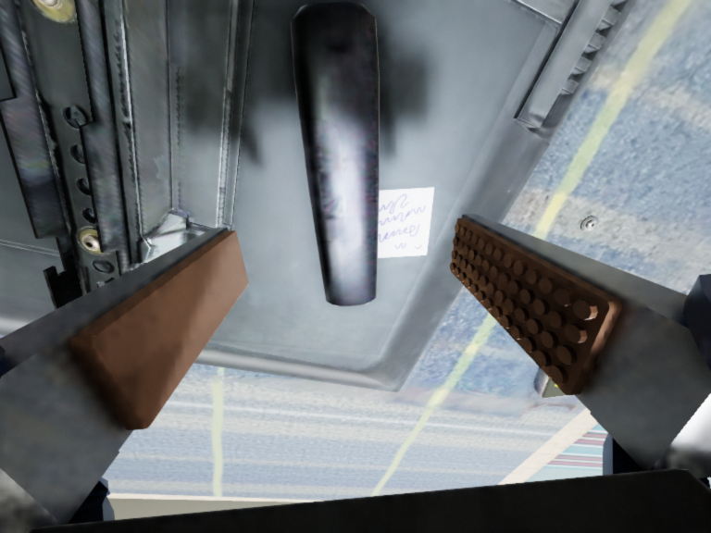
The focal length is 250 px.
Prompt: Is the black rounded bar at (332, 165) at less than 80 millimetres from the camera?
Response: No

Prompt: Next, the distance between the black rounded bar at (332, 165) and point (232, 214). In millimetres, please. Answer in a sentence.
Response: A string stretched from the black rounded bar at (332, 165) to point (232, 214) would measure 80 millimetres.

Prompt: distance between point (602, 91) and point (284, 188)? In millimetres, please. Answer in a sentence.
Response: The 3D distance between point (602, 91) and point (284, 188) comes to 255 millimetres.

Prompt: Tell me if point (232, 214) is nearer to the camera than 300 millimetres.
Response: Yes

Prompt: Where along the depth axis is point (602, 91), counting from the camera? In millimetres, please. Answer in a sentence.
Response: In camera coordinates, point (602, 91) has a depth of 195 millimetres.

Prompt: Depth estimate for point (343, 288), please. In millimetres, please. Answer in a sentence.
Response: The picture puts point (343, 288) at a depth of 188 millimetres.

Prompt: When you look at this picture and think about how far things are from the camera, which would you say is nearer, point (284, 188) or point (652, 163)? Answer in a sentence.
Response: Depth-wise, of point (284, 188) and point (652, 163), the nearer is point (284, 188).

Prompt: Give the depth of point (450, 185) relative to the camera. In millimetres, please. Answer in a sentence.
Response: Along the camera's viewing axis, point (450, 185) is 174 millimetres out.

